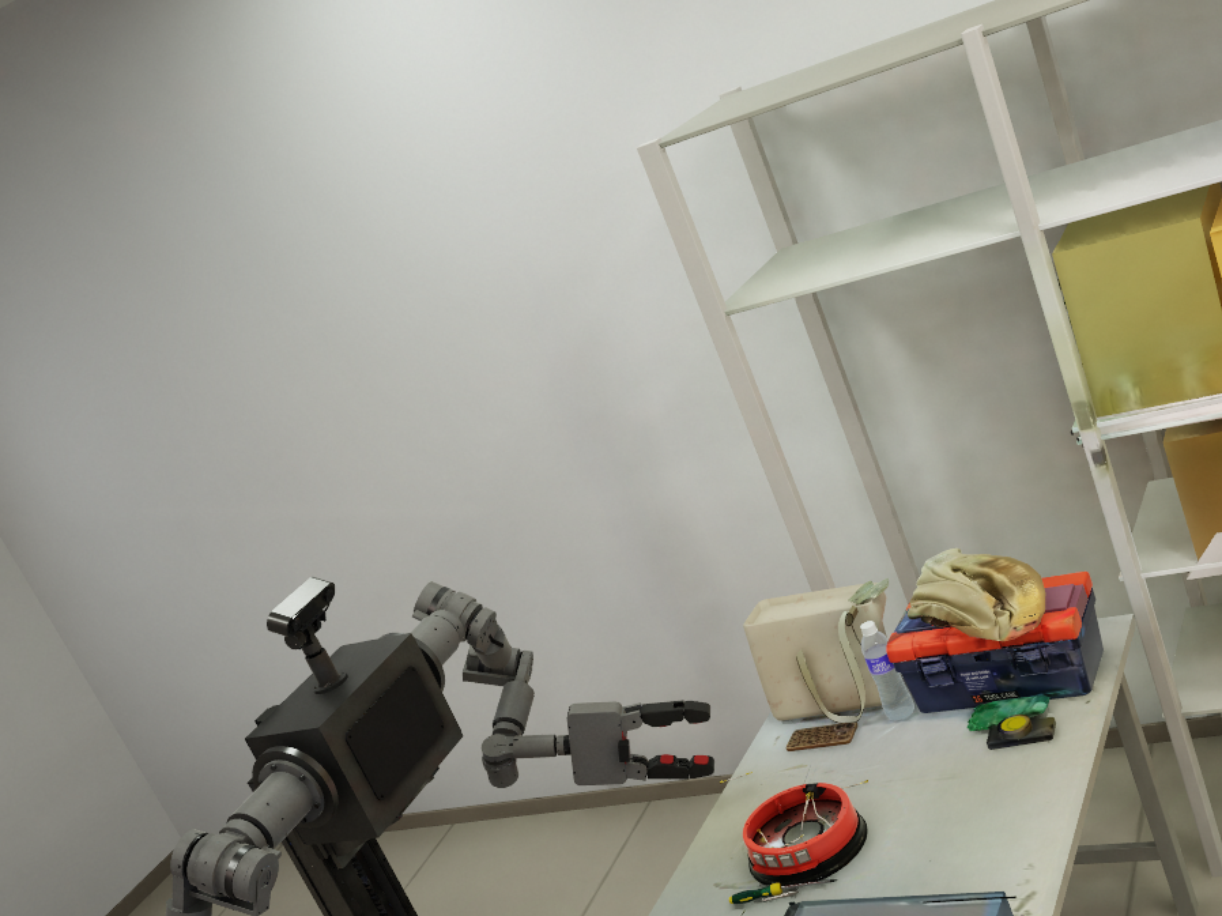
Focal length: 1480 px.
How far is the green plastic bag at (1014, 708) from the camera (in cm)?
290.7
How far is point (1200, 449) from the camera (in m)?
3.02
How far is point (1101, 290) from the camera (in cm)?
295.4
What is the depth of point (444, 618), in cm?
302.8
